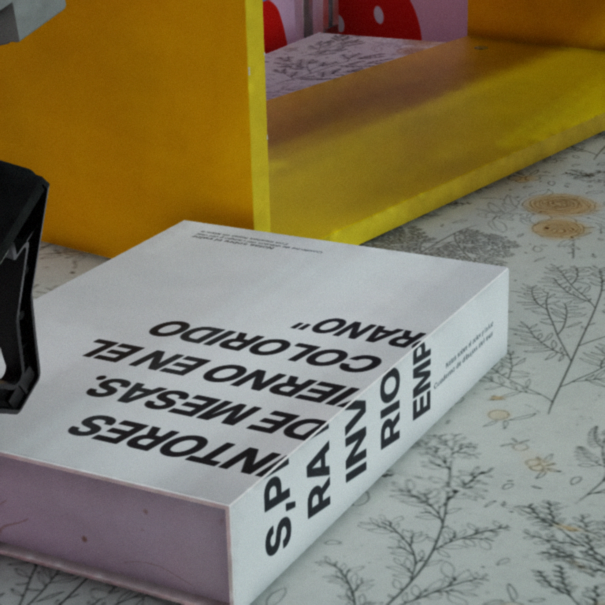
How far is the white book seen at (219, 336) from me, looking through this camera (centimetres)? Just the number.
=> 55.6
How far back from the lens is pixel (53, 18) (centimetres)? Just the number.
=> 72.7
How far from the camera would you say pixel (18, 374) is (centimetres)? Just the number.
=> 43.3
Tell me how far into the scene pixel (307, 307) sits, measured from the camera. [centimetres] Just the number.
=> 58.1
Is it pixel (458, 579) or pixel (563, 55) that's farther from the camera?
=> pixel (563, 55)
The white book seen at (219, 336) is how far from pixel (458, 579) (centimetres)? Just the number.
=> 13.6
How far away from the viewer does pixel (176, 120) sit (centimetres)? Just the number.
=> 69.9
Let me know the depth of pixel (103, 447). [centimetres] Just the number.
=> 47.5
